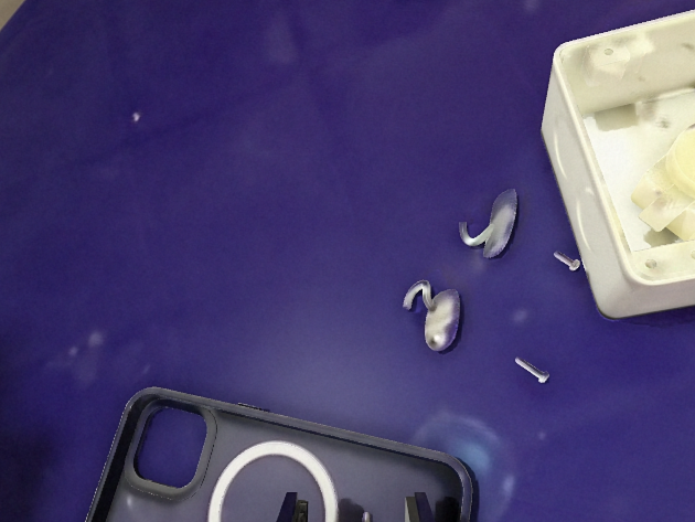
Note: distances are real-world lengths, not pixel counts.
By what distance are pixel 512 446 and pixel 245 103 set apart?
0.742 feet

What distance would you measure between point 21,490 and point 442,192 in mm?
241

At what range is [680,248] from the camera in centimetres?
16.0

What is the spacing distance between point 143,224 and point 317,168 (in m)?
0.10

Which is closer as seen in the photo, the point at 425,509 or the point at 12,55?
the point at 425,509

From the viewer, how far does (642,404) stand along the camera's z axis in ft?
0.61

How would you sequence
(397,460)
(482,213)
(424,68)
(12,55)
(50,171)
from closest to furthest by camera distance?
(397,460), (482,213), (424,68), (50,171), (12,55)

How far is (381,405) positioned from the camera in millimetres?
208

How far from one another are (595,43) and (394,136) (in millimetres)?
98

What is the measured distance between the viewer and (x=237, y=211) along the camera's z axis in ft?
0.86

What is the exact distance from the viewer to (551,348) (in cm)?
20.1

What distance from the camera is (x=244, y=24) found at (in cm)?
31.4

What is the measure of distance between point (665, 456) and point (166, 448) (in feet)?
0.67

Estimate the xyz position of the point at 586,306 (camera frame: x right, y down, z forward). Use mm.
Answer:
(99, 19, 204)

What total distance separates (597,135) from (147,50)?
27.2cm

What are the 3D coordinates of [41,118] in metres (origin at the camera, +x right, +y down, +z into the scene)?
(-0.194, -0.090, 0.323)

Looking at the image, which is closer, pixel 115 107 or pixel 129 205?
pixel 129 205

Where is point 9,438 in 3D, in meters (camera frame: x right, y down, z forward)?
(-0.163, 0.086, 0.242)

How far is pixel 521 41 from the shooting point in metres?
0.26

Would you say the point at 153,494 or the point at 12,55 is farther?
the point at 12,55

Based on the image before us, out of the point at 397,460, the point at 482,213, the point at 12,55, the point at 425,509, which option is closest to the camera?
the point at 425,509

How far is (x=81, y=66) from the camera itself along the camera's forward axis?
0.33 meters

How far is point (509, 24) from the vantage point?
26.8 cm
